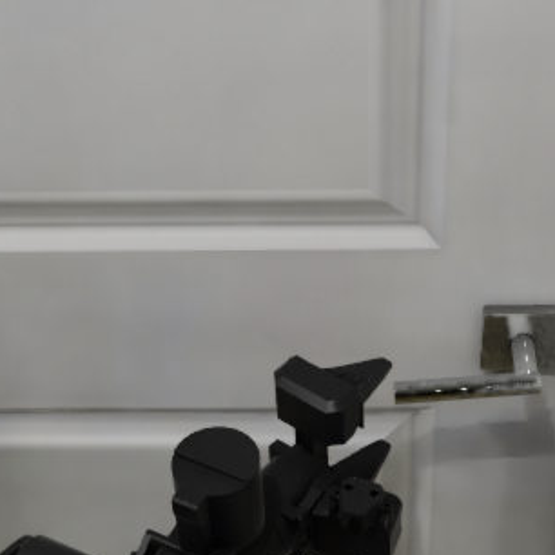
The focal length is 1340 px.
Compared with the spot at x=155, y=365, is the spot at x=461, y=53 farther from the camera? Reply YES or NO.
NO.
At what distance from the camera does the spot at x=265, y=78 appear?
I'd say 93.1 cm.
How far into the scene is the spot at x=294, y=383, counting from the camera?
91.6 cm from the camera.
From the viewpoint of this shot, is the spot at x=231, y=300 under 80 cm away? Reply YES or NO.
NO.
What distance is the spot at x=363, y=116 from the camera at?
I'd say 94.8 cm.
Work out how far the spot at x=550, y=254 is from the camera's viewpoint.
It's 102.1 cm away.
